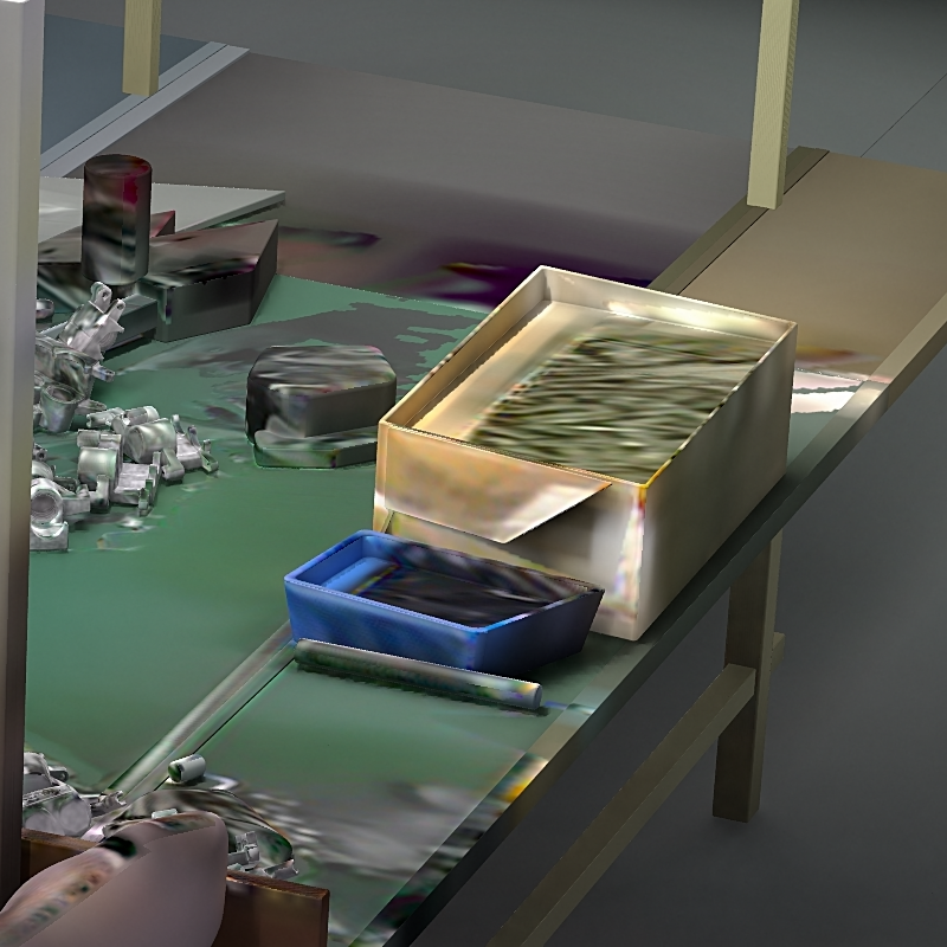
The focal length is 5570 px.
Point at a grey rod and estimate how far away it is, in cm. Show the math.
Location: (359, 663)
Endpoints: (295, 649), (541, 697)
Apparent size = √((541 - 295)² + (697 - 649)²) = 251 px
True size ≈ 20.1 cm
Depth = focal length × true size / apparent size = 5570 × 20.1 / 251 = 446.0 cm
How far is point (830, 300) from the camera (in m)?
5.191
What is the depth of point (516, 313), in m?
4.723
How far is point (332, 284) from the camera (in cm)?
513.6
